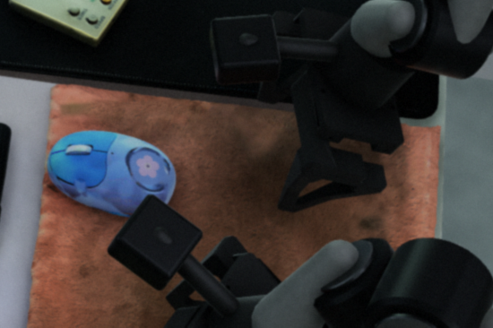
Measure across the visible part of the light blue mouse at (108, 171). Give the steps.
Real span ≈ 9.3 cm
Edges: (48, 155), (173, 189)
Span in pixels = sqrt((173 - 48)^2 + (189 - 155)^2) = 130 px
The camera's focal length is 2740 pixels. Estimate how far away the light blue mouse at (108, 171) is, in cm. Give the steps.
Depth = focal length * real span / span in pixels = 2740 * 9.3 / 130 = 196.0 cm
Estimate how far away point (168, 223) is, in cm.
164.0
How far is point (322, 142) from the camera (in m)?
1.833
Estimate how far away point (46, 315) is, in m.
1.905
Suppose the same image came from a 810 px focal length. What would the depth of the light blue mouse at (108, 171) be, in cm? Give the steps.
Depth = focal length * real span / span in pixels = 810 * 9.3 / 130 = 57.9 cm
